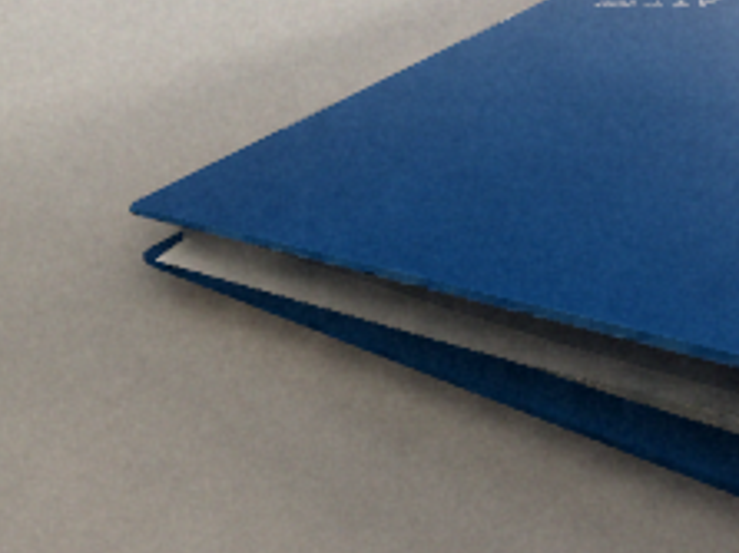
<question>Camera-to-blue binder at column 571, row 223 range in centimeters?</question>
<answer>The depth at the blue binder at column 571, row 223 is 10.6 centimetres.</answer>
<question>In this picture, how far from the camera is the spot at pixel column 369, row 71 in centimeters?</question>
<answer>The estimated depth of the spot at pixel column 369, row 71 from the camera is 24.1 centimetres.</answer>
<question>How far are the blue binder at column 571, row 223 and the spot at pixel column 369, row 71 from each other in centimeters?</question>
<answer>Going straight from the blue binder at column 571, row 223 to the spot at pixel column 369, row 71 covers 15.1 centimetres.</answer>
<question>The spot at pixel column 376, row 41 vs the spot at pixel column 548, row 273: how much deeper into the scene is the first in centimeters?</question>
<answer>Along the optical axis, the spot at pixel column 376, row 41 lies beyond the spot at pixel column 548, row 273 by 17.9 centimetres.</answer>
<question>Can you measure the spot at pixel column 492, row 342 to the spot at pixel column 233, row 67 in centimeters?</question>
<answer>The Euclidean distance from the spot at pixel column 492, row 342 to the spot at pixel column 233, row 67 measures 19.1 centimetres.</answer>
